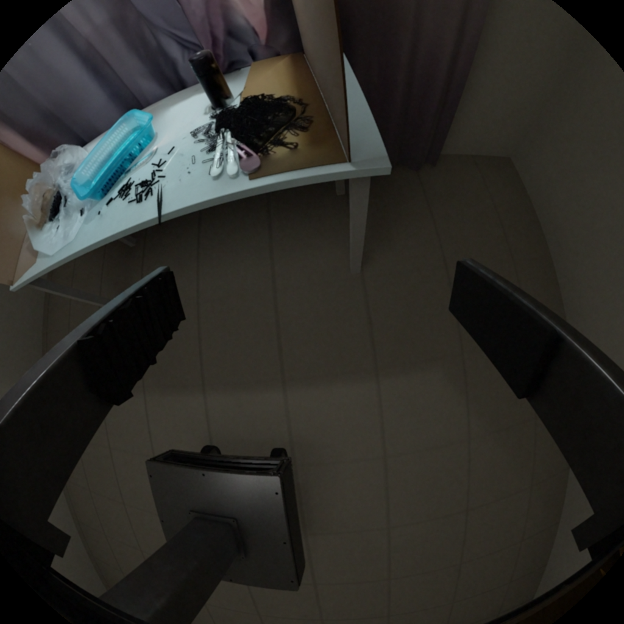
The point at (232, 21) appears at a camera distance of 39.0 cm.
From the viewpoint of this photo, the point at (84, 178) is 54.1 cm away.
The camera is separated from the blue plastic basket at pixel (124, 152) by 48.8 cm.
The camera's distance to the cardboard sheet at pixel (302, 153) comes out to 46.2 cm.
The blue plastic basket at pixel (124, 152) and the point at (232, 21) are 45.7 cm apart.
